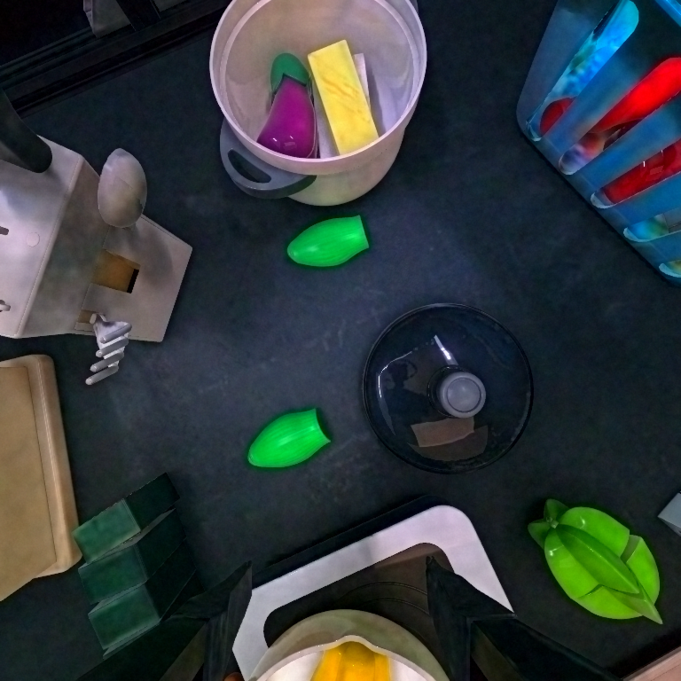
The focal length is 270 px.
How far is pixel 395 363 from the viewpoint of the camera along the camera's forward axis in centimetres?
17.8

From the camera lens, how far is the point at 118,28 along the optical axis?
191 mm

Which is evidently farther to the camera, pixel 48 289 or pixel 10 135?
pixel 48 289

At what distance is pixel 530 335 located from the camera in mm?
191

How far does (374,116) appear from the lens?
200 millimetres

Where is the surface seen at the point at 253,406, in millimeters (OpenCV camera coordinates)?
(-63, 48, 194)

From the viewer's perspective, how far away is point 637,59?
11.7 centimetres

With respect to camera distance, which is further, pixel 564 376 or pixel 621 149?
pixel 564 376

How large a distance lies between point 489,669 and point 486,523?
14.6 cm

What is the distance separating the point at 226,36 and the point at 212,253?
121mm

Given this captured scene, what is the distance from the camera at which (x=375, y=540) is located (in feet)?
0.502

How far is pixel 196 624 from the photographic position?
69mm

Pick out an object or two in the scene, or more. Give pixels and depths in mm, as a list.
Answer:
- green toy food [569, 554]: 150 mm
- black round lid [439, 388]: 160 mm
- dark green block [151, 606]: 151 mm

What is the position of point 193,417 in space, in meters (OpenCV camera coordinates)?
(-0.107, 0.056, 0.195)

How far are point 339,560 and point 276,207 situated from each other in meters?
0.235

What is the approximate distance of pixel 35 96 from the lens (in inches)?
8.17

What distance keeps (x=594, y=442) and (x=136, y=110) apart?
41.9cm

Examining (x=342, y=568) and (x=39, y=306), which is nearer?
(x=39, y=306)
